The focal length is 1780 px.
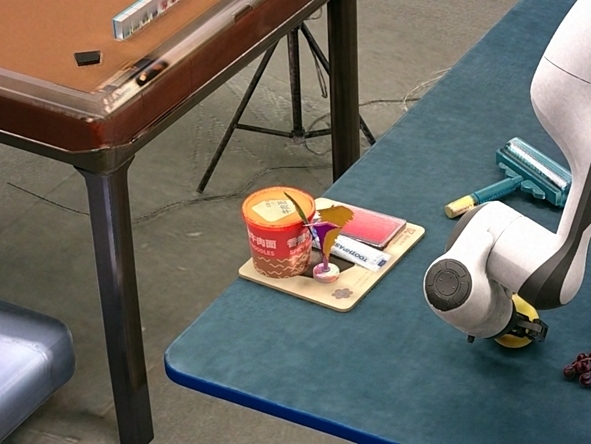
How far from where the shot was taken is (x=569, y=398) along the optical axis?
2.584 meters

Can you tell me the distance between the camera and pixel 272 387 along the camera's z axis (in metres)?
2.633

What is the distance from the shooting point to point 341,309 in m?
2.779

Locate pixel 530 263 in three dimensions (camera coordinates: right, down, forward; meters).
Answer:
(0.313, 0.055, 2.378)

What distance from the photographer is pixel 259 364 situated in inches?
105.54

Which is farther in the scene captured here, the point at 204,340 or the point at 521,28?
the point at 521,28

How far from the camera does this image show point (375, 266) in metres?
2.866

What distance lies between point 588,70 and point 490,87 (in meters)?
1.039

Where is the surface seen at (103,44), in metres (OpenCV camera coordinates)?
(-0.384, -0.353, 3.556)

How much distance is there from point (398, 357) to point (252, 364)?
22.0 cm

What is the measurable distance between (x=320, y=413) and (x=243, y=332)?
23.1 centimetres

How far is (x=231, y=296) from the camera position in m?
2.829

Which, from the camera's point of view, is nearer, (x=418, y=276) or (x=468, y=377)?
(x=468, y=377)

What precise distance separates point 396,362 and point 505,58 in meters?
0.971

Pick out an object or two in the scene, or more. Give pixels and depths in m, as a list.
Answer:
- colourful ornament (330,224): 2.732 m
- beige board (357,287): 2.824 m
- red container (294,250): 2.823 m
- teal lint roller (526,160): 3.047 m

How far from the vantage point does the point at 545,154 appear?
10.327 feet

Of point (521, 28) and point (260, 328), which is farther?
point (521, 28)

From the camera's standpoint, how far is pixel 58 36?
3596 mm
